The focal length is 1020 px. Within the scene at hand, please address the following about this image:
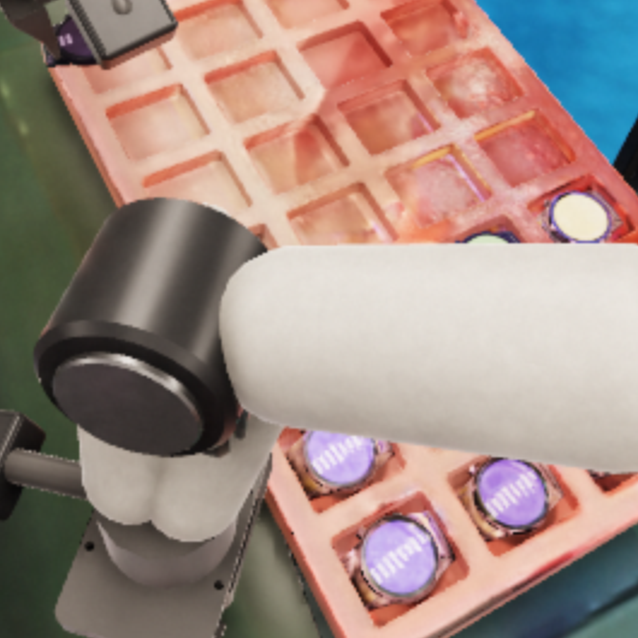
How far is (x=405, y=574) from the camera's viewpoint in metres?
0.533

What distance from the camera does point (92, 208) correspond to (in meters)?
0.653

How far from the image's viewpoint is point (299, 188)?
0.631 meters

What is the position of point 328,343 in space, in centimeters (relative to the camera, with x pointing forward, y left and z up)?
(28.0, -0.3, -0.6)

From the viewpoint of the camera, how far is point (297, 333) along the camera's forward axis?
28.3cm

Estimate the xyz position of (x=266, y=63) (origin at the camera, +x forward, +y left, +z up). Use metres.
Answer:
(0.691, 0.037, 0.178)

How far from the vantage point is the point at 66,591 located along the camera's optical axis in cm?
44.2

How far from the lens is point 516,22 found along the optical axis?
1.744 meters

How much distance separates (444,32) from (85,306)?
497 millimetres

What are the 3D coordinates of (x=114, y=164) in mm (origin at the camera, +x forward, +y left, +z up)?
(629, 128, 97)

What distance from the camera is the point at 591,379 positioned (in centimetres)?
25.7

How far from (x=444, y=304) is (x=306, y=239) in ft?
1.190

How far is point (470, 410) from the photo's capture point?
271 mm

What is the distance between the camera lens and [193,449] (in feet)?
1.054

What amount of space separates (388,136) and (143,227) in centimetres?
38.6
